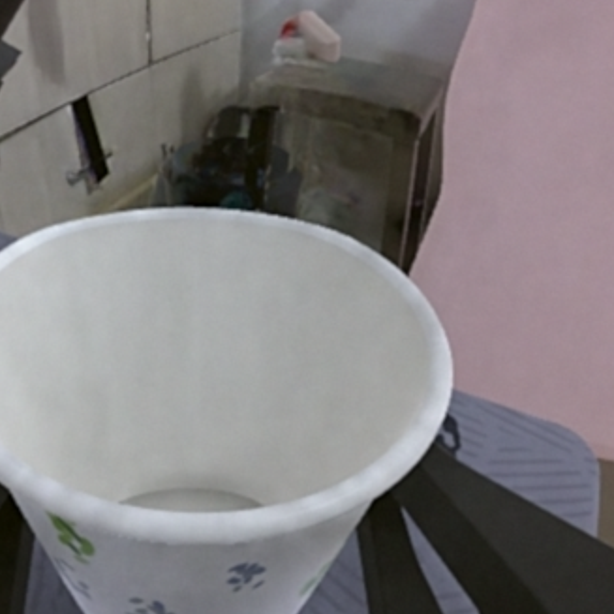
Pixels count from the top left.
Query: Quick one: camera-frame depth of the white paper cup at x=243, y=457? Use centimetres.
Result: 13.5cm
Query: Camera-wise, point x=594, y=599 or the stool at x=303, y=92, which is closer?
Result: point x=594, y=599
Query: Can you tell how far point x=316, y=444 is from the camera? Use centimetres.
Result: 12.1cm
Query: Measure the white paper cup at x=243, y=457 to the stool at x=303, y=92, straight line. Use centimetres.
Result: 66.7cm
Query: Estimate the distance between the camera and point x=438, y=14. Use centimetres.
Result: 100.1cm
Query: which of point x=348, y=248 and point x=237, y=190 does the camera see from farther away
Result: point x=237, y=190
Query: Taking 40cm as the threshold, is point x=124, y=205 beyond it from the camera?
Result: yes
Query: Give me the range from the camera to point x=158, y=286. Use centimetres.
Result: 11.1cm
